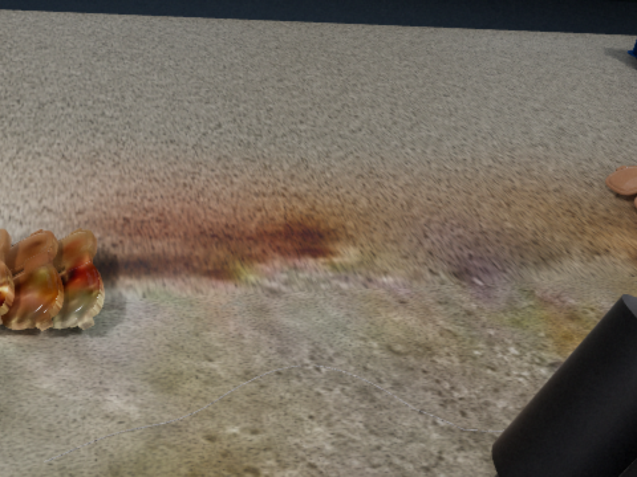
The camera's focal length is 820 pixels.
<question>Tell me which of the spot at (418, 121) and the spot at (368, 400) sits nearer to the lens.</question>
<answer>The spot at (368, 400).</answer>
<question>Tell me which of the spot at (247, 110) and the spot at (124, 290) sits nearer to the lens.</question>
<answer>The spot at (124, 290).</answer>
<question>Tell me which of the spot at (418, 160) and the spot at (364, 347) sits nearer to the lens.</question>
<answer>The spot at (364, 347).</answer>
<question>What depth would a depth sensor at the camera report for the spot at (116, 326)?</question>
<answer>~59.1 centimetres.</answer>
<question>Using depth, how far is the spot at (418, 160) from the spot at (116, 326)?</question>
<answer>~45.6 centimetres.</answer>
